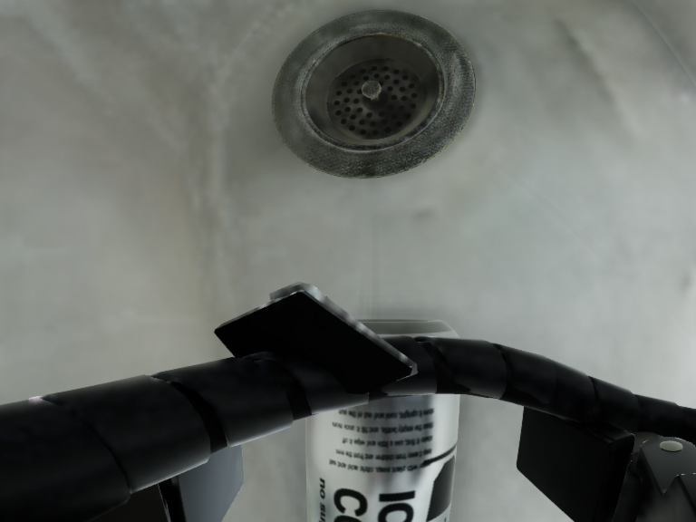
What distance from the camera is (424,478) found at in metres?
0.096

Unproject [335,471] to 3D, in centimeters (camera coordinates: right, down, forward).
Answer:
(-0.4, 6.8, 10.0)

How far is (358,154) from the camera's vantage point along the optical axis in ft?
0.570

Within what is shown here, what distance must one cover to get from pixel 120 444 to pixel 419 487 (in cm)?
10.3

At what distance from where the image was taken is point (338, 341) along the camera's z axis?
0.044 m

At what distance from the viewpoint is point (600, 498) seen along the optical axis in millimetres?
45

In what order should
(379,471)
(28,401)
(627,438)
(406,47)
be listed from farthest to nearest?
(406,47) > (379,471) > (627,438) > (28,401)

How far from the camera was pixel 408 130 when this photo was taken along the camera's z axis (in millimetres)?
176

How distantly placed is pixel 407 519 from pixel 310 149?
0.173 m

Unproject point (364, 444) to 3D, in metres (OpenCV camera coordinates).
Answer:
(0.005, 0.056, 0.097)

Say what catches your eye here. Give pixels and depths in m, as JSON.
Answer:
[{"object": "sink strainer", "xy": [361, 109], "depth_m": 0.197}]

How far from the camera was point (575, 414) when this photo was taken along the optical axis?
0.192 ft

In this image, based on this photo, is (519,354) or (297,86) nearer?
(519,354)

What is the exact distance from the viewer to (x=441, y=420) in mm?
102

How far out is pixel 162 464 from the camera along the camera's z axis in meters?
0.024

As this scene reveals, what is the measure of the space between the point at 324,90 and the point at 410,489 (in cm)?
20.8

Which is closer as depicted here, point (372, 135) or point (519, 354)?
point (519, 354)

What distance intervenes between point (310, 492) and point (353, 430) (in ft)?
0.124
